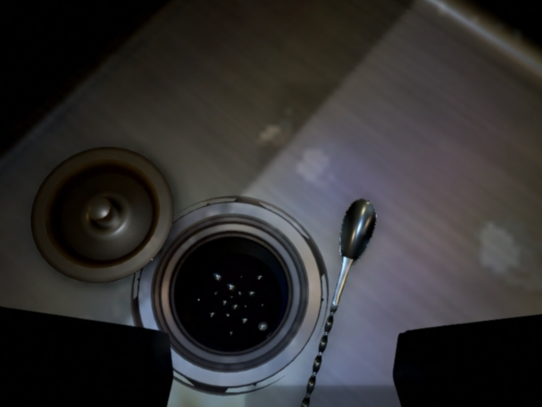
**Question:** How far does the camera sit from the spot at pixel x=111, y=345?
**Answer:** 2.5 inches

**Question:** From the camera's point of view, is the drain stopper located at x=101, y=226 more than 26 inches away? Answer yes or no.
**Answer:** no

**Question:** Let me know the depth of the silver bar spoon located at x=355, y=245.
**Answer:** 11.5 inches

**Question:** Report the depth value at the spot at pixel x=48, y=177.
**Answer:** 11.4 inches

